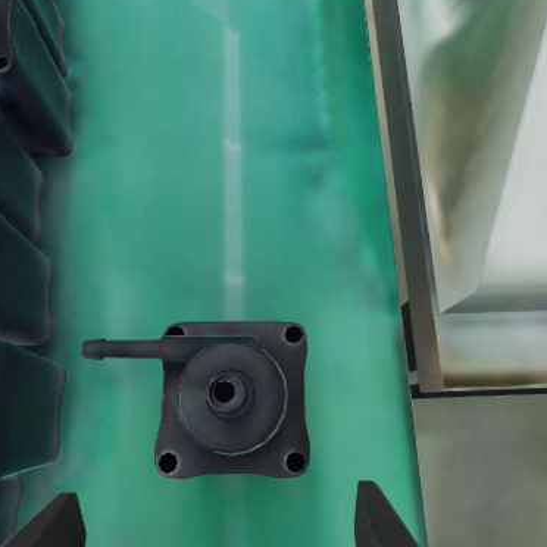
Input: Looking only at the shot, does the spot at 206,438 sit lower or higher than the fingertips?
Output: The spot at 206,438 is higher in the shot.
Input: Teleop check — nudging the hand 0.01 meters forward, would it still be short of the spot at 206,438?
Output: Yes
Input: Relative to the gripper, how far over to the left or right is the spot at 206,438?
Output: 0.006 meters left to line up with the spot at 206,438.
